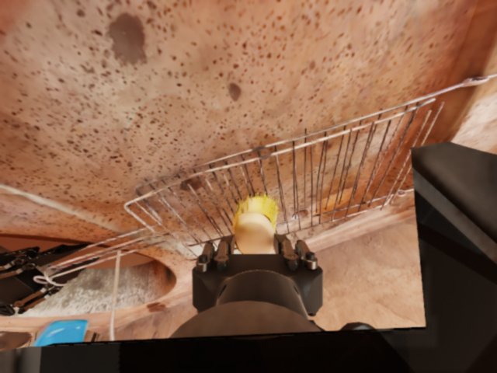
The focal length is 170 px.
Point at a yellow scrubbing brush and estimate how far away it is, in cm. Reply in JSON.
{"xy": [260, 235], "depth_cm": 19.6}
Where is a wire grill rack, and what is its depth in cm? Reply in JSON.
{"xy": [476, 81], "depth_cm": 16.2}
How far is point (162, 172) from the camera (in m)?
0.205
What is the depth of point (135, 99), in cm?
14.1
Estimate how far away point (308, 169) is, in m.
0.266
